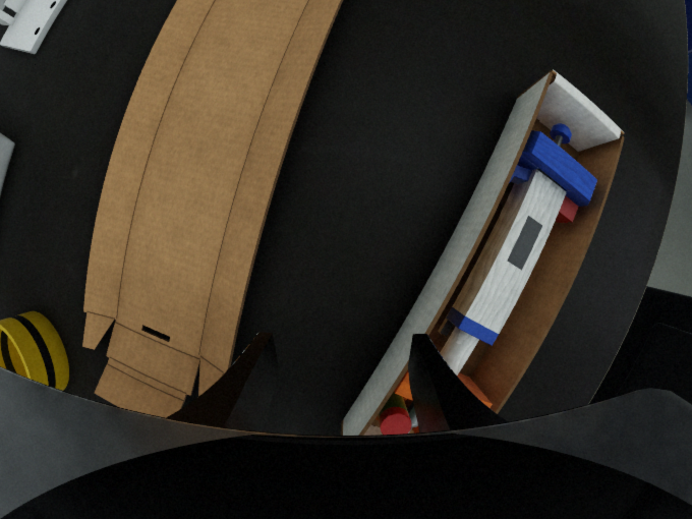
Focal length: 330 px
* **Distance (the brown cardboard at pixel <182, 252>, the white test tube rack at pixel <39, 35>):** 303 millimetres.
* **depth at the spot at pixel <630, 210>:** 209 millimetres.
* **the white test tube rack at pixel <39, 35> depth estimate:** 180 millimetres.
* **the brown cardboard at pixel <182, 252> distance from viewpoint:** 207 millimetres.
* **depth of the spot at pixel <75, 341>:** 217 millimetres.
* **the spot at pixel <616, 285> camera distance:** 215 millimetres.
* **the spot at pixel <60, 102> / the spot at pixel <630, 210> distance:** 507 millimetres.
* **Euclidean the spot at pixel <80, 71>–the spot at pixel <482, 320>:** 371 millimetres.
